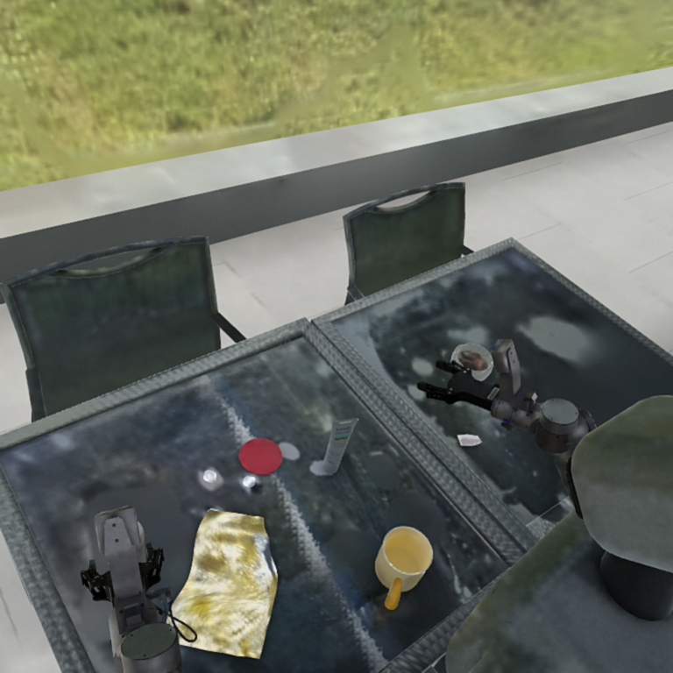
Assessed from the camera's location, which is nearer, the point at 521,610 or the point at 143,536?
the point at 521,610

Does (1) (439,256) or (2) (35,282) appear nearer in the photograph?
(2) (35,282)

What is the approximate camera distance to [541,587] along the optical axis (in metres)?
0.609

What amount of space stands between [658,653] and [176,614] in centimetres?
76.7

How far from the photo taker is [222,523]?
1196mm

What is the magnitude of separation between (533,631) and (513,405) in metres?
0.629

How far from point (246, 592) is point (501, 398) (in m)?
0.574

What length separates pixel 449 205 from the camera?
6.618 feet

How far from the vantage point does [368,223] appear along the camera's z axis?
1842 millimetres

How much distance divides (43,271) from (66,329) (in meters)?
0.151

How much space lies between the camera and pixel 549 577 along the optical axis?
2.030 ft

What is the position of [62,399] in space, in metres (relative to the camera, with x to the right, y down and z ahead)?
(-0.679, 0.155, 1.589)

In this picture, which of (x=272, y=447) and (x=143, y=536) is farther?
(x=272, y=447)

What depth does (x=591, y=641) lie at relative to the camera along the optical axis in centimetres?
57.9

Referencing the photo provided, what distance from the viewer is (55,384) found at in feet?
5.050

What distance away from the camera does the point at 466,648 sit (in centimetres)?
67.6

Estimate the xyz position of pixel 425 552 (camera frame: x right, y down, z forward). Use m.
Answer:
(0.163, 0.397, 1.177)
